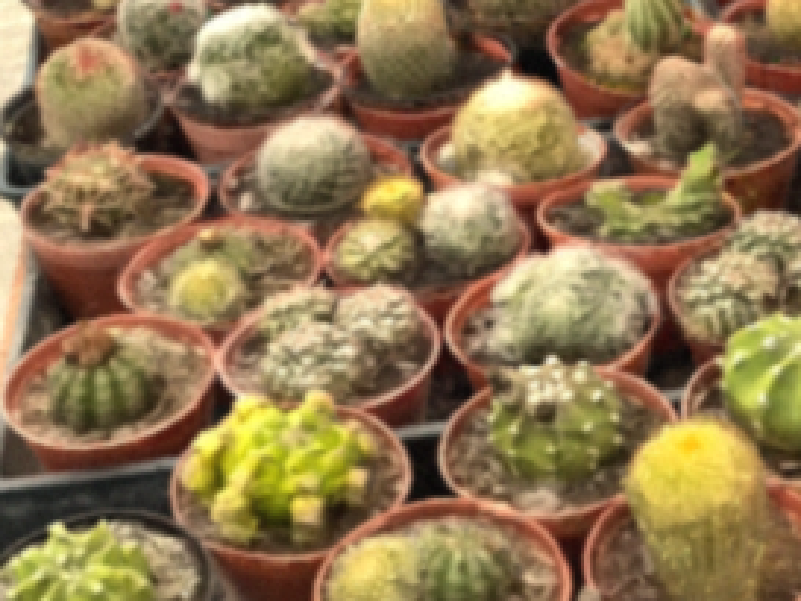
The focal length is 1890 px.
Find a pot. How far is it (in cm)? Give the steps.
Position in the image: (63, 403)
Opposite edges: (0, 403), (216, 376)
Size in pixels = sqrt((216 - 0)^2 + (403 - 376)^2) = 218 px
Physical size: about 9.9 cm
Distance = focal length * physical size / size in pixels = 1890 * 9.9 / 218 = 85.8 cm
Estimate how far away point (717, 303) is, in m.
0.86
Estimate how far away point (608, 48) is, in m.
1.08
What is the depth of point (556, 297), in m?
0.86
